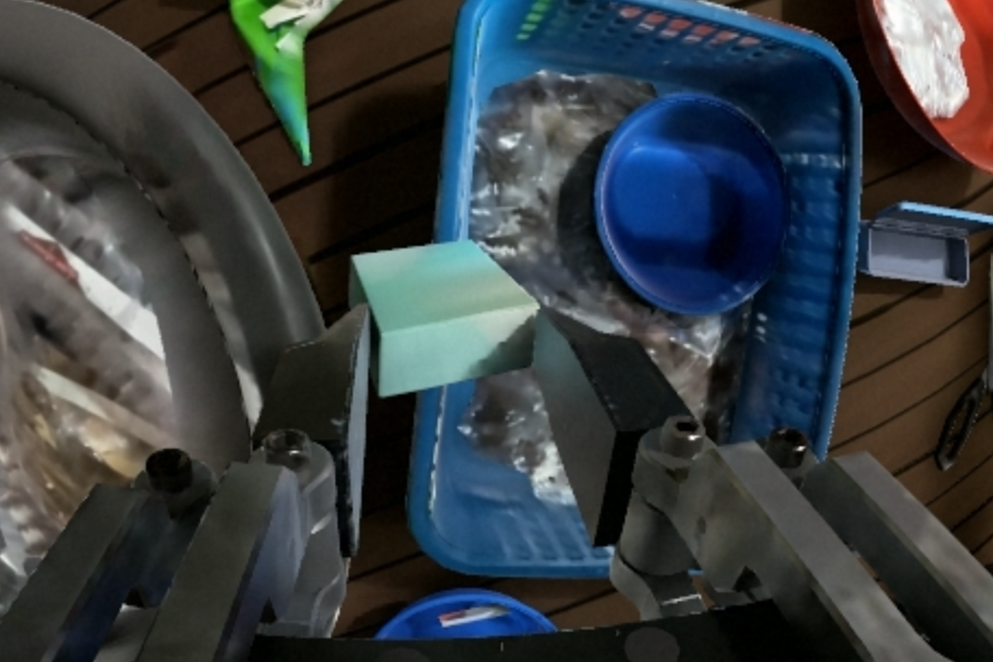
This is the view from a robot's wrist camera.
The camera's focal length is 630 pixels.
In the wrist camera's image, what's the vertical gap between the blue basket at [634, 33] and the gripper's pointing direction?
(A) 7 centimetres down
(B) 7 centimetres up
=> (B)
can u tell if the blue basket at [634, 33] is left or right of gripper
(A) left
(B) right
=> (B)
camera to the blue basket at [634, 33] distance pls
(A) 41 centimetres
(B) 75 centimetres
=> (A)
